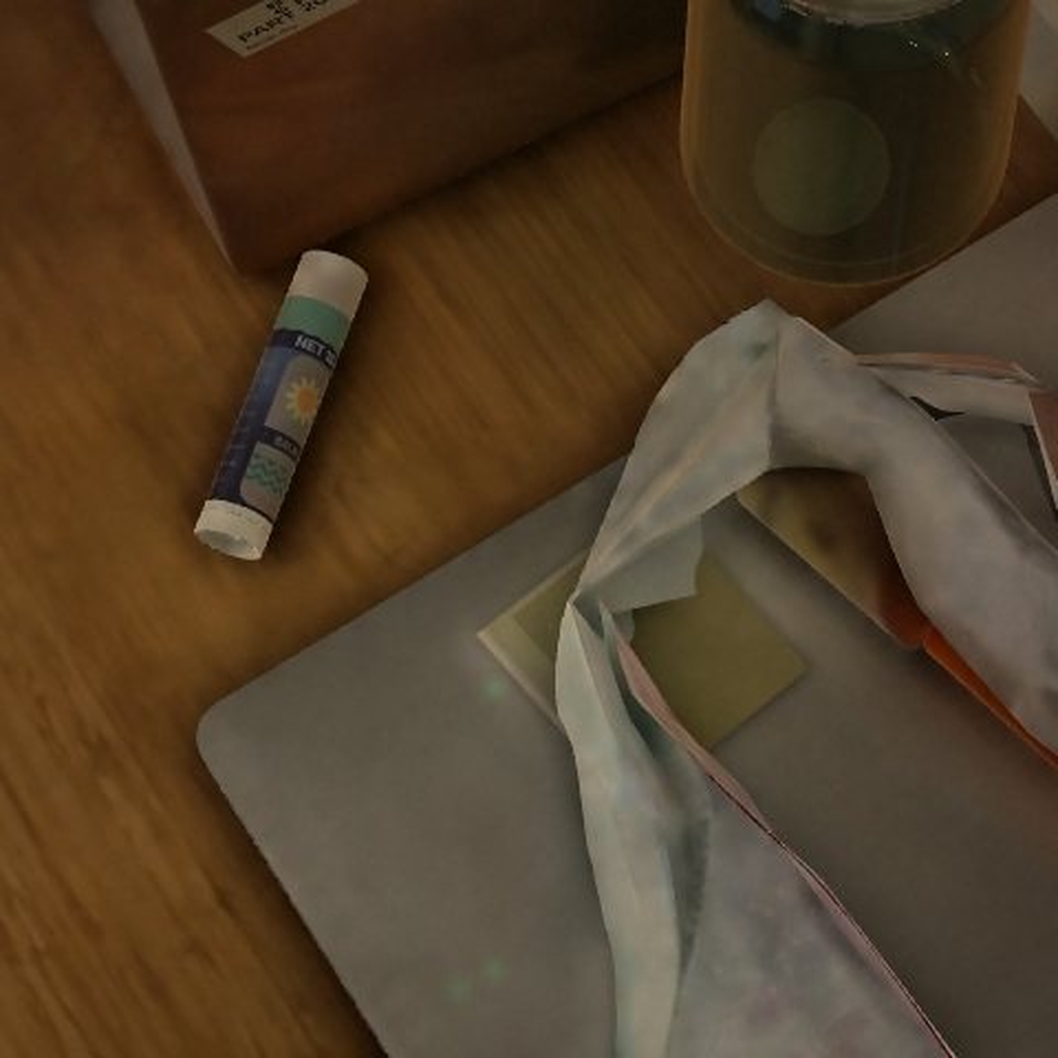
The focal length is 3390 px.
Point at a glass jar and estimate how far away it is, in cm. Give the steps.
Location: (810, 93)
Edge pixels: (681, 143), (1011, 143)
Size in the image = 1011 − 681 = 330 px
Real size ≈ 9.5 cm
Distance = focal length × real size / size in the image = 3390 × 9.5 / 330 = 97.6 cm
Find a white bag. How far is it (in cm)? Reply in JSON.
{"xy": [728, 951], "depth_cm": 89.6}
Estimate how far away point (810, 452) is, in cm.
93.6
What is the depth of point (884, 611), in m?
0.934
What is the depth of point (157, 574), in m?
0.998
